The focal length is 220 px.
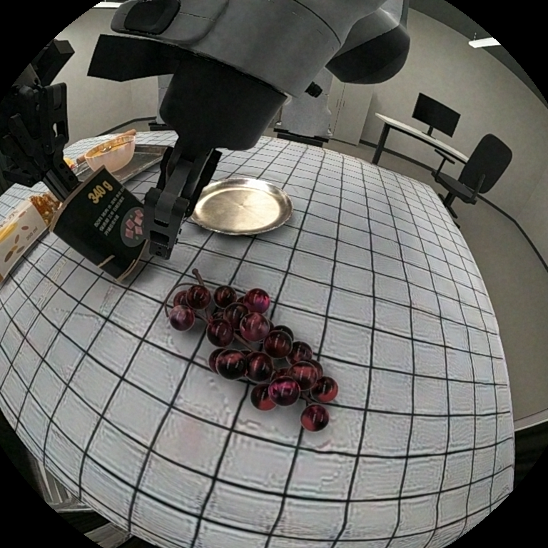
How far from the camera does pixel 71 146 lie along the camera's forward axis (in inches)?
21.22

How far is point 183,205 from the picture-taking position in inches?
4.31

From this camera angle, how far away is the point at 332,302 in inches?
8.10

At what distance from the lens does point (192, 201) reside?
151mm

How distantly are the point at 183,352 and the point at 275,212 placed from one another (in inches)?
8.02

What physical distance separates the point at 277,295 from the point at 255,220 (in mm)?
110

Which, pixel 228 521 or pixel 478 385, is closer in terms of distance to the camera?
pixel 228 521

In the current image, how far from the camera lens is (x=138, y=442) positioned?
101 millimetres

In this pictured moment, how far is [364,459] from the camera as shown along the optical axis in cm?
11.5

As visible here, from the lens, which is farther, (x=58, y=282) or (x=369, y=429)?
(x=58, y=282)

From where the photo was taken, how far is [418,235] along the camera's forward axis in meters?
0.308

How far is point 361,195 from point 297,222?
0.540 feet

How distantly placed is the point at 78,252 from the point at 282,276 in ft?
0.649

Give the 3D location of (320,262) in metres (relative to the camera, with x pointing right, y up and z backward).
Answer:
(0.050, 0.012, -0.238)

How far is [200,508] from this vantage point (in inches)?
3.18

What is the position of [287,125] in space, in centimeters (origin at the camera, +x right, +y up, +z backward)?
(4.0, 45.3, -57.2)

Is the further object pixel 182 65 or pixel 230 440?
pixel 230 440
